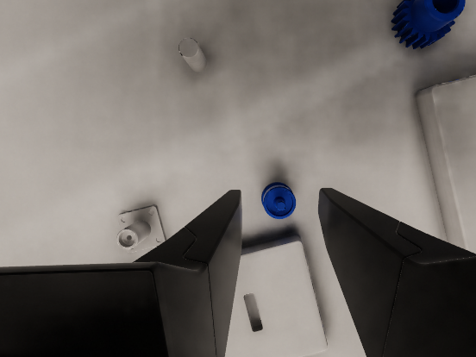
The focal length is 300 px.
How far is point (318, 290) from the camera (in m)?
0.14
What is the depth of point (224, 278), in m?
0.07
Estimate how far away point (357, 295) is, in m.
0.08
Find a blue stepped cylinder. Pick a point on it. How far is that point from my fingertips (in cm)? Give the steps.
Where the fingertips would meet: pixel (280, 203), depth ≈ 11.0 cm
Blue stepped cylinder: pixel (273, 203), depth ≈ 12.1 cm
Forward = object depth - fingertip depth = 12.1 - 11.0 = 1.1 cm
Right of the fingertips ≈ -0.2 cm
Down from the fingertips ≈ 0.2 cm
Total distance = sqrt(forward^2 + right^2 + down^2) = sqrt(1.1^2 + (-0.2)^2 + 0.2^2) = 1.1 cm
